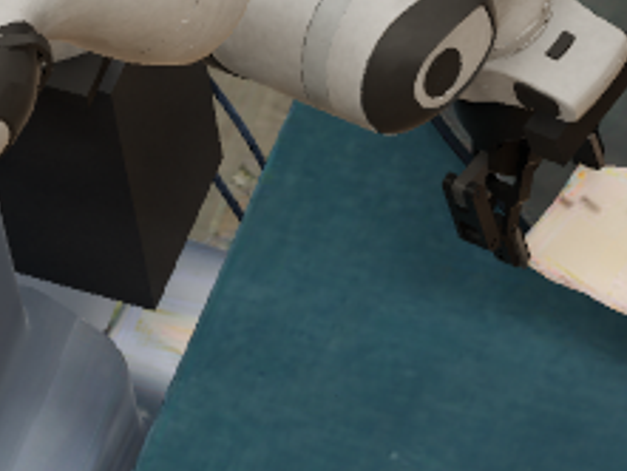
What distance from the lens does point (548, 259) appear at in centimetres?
298.6

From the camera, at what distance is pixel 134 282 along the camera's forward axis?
11.243 feet

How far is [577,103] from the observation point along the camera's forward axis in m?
2.83

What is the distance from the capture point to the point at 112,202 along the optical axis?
333.9cm

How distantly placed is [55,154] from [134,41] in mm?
770

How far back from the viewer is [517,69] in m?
2.84

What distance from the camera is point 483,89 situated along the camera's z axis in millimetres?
2861

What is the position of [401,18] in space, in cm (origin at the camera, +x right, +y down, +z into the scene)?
(5.1, -12.6, 274.4)

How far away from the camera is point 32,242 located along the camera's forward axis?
3.43 meters

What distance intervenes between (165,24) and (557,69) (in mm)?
373

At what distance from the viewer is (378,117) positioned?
2762 millimetres

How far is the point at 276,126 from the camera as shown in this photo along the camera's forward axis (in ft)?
13.20

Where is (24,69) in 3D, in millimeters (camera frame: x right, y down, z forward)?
(-151, -87, 2463)

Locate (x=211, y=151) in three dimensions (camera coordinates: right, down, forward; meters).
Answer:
(-0.075, -0.062, 3.485)
